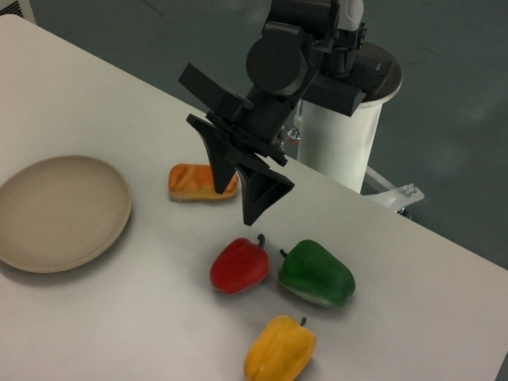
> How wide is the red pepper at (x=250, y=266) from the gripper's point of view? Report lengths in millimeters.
It's about 84 millimeters across.
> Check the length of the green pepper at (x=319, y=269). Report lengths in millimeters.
Looks like 111 millimeters.
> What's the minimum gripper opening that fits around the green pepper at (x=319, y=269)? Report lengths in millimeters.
Maybe 69 millimeters.
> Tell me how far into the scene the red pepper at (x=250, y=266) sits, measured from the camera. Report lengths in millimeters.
I'd estimate 700 millimeters.
